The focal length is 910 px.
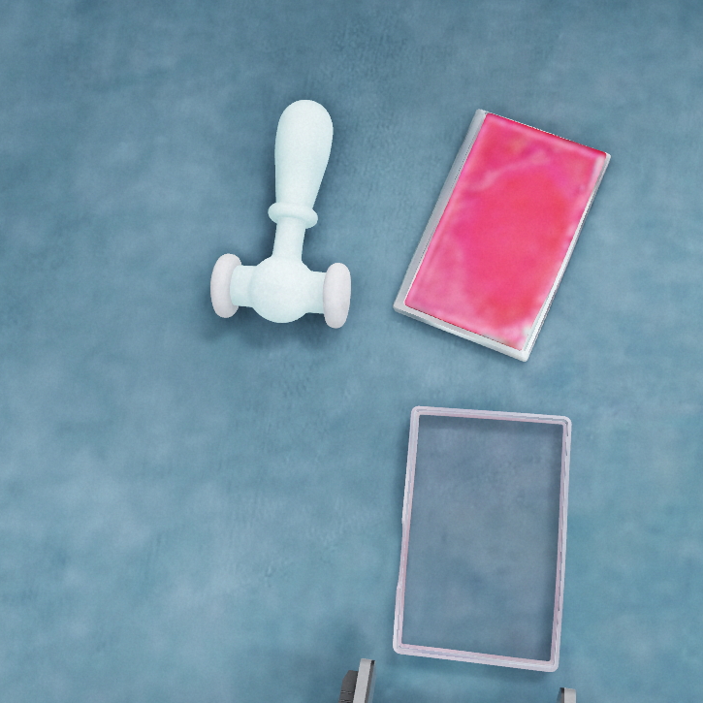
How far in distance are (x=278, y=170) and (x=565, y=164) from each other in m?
0.15

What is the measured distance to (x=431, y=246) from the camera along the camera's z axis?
1.624 ft

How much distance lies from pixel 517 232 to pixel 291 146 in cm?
13.0

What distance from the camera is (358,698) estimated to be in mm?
412

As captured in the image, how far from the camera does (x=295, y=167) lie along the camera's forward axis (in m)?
0.49

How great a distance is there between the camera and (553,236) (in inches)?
19.15

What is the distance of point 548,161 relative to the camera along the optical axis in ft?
1.62

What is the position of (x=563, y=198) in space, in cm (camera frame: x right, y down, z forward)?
(11.4, -8.2, 48.9)

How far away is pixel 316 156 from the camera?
496mm

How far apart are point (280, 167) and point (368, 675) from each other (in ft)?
0.87

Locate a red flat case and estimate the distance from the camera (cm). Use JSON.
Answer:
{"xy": [494, 188], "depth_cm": 49.5}

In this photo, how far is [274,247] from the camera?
49.4 cm

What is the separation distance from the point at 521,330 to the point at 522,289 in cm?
2.2

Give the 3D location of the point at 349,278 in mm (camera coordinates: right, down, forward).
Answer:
(-1, -39, 492)

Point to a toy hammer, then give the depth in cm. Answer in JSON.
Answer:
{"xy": [278, 285], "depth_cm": 47.6}

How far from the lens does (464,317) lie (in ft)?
1.59
